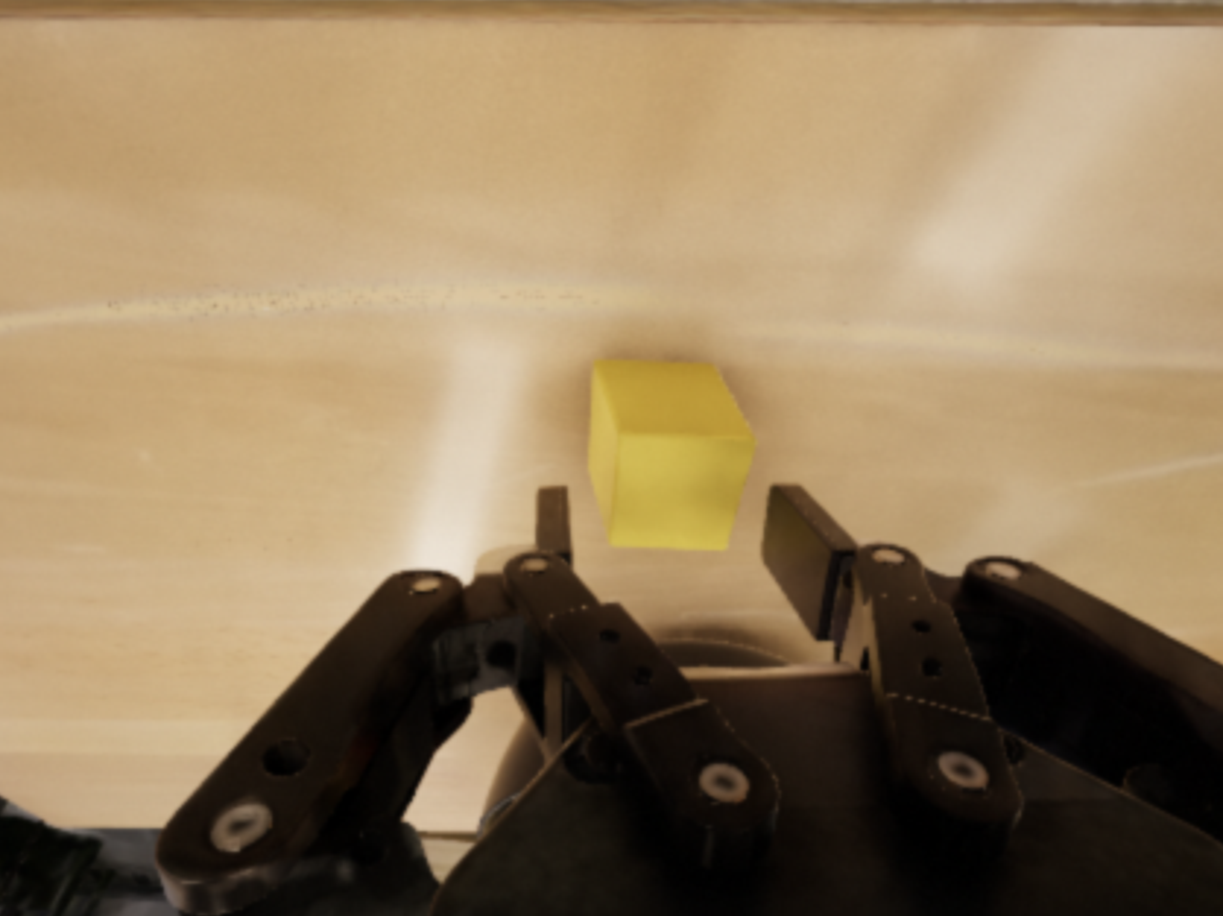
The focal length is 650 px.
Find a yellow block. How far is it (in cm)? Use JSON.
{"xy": [650, 460], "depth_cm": 15.5}
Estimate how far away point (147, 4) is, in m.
0.127
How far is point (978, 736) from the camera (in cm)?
7.3
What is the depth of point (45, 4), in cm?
12.6
